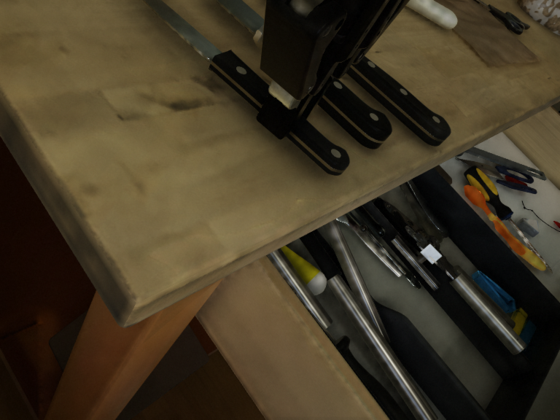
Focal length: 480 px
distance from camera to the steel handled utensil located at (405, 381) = 44.3 cm
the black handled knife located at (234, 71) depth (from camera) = 29.3 cm
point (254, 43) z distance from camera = 35.6 cm
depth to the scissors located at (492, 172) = 81.6 cm
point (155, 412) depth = 103.3 cm
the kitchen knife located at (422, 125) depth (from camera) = 37.5 cm
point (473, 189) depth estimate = 73.5 cm
